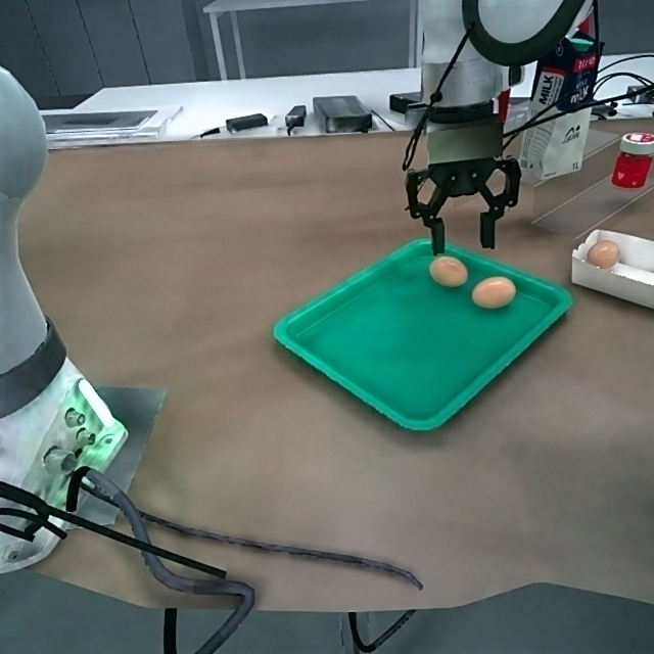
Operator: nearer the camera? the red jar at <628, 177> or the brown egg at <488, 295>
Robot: the brown egg
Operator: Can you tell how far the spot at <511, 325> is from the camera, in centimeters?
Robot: 67.6 centimetres from the camera.
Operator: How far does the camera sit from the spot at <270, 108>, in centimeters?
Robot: Close to 162.4 centimetres.
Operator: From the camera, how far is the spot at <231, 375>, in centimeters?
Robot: It's about 64.5 centimetres away.
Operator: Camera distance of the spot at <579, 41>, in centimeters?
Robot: Approximately 71.4 centimetres.
